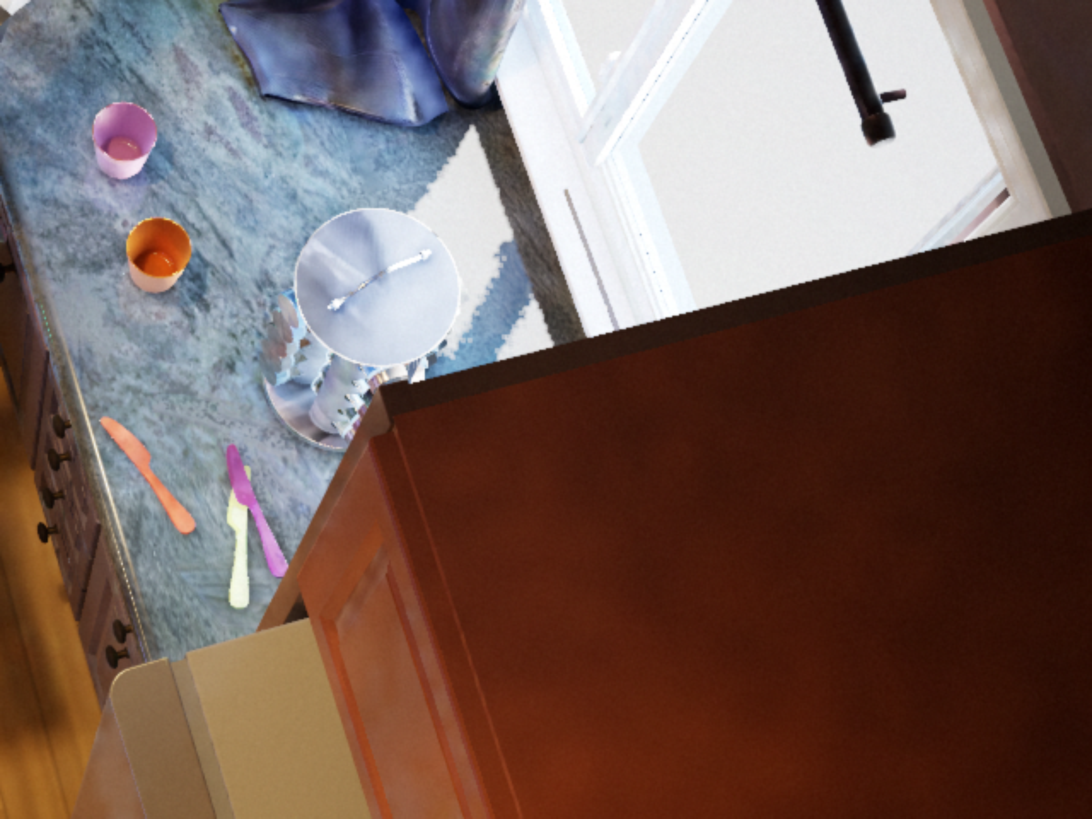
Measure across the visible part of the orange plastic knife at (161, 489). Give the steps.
Physical size: about 16.8 cm
Edge pixels: (110, 418), (192, 532)
Size in pixels = sqrt((192 - 110)^2 + (532 - 418)^2) = 140 px
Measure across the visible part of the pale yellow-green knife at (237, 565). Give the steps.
Physical size: about 13.4 cm
Edge pixels: (236, 498), (239, 609)
Size in pixels = sqrt((239 - 236)^2 + (609 - 498)^2) = 111 px
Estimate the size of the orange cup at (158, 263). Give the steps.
Physical size: about 9.0 cm
Edge pixels: (158, 217), (158, 291)
Size in pixels = 291 - 217 = 74 px
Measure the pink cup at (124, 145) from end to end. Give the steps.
Physical size: about 9.4 cm
Edge pixels: (124, 102), (124, 179)
Size in pixels = 179 - 102 = 77 px
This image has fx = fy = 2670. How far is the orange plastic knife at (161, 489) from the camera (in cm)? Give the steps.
Depth = focal length * physical size / size in pixels = 2670 * 16.8 / 140 = 320.4 cm
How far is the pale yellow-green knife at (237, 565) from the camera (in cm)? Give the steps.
Depth = focal length * physical size / size in pixels = 2670 * 13.4 / 111 = 322.3 cm
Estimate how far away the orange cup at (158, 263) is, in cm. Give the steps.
Depth = focal length * physical size / size in pixels = 2670 * 9.0 / 74 = 324.7 cm
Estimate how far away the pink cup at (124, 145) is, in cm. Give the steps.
Depth = focal length * physical size / size in pixels = 2670 * 9.4 / 77 = 325.9 cm
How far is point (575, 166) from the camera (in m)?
3.295
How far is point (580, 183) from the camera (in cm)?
329.0
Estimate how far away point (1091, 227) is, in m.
2.016
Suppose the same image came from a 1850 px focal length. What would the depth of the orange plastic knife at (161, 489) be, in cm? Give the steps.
Depth = focal length * physical size / size in pixels = 1850 * 16.8 / 140 = 222.0 cm
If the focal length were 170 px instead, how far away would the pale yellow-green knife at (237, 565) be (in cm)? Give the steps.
Depth = focal length * physical size / size in pixels = 170 * 13.4 / 111 = 20.5 cm
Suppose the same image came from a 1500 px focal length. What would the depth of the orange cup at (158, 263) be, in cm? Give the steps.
Depth = focal length * physical size / size in pixels = 1500 * 9.0 / 74 = 182.4 cm
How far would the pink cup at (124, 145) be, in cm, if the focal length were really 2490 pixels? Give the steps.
Depth = focal length * physical size / size in pixels = 2490 * 9.4 / 77 = 304.0 cm
